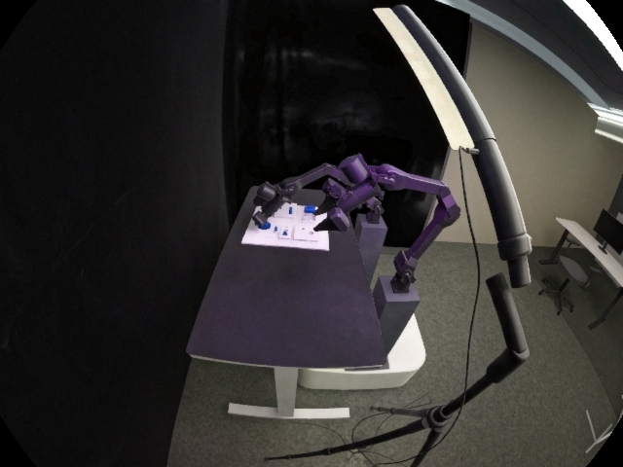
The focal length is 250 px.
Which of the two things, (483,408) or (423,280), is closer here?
(483,408)

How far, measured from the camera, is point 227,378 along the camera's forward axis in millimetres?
1296

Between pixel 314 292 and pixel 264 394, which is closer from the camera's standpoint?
pixel 314 292

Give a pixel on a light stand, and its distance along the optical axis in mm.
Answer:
(410,35), 326 mm

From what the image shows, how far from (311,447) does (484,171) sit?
4.765ft

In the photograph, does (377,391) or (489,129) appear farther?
(377,391)

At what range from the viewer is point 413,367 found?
116.6cm

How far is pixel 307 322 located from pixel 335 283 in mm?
209

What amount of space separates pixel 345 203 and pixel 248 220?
2.222 ft

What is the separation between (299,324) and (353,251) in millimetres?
454

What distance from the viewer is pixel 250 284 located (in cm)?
86.0

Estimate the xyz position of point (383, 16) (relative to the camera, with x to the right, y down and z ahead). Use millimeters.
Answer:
(142, -432, 345)

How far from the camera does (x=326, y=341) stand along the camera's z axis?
0.691m

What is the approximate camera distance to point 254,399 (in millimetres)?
1211

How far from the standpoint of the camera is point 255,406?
3.778 ft

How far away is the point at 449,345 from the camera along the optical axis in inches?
62.22

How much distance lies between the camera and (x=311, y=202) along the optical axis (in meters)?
1.432

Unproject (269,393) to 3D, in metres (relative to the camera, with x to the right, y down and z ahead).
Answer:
(-0.252, 0.955, 1.256)
